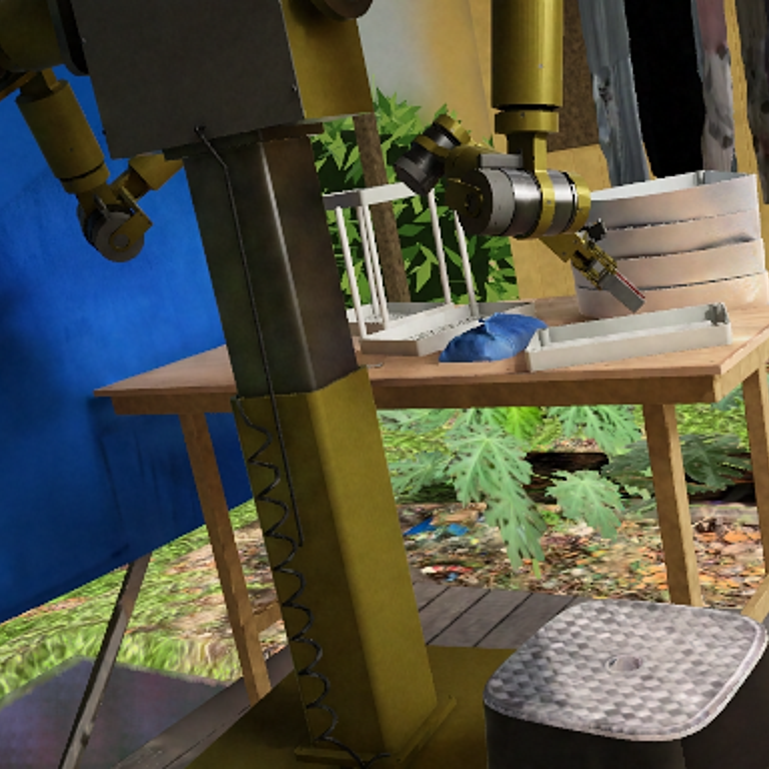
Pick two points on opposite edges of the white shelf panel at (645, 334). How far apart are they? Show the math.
True span ≈ 27.9 cm
Edges: (524, 352), (730, 322)
Span in pixels = √((730 − 524)² + (352 − 322)²) = 208 px
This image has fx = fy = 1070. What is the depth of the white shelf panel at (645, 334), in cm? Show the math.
Depth = focal length × true span / span in pixels = 1070 × 27.9 / 208 = 143.5 cm
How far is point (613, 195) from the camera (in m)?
1.829
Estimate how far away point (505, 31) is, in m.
1.182
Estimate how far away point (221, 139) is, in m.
1.278
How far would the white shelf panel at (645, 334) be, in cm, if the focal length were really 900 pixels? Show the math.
Depth = focal length × true span / span in pixels = 900 × 27.9 / 208 = 120.7 cm
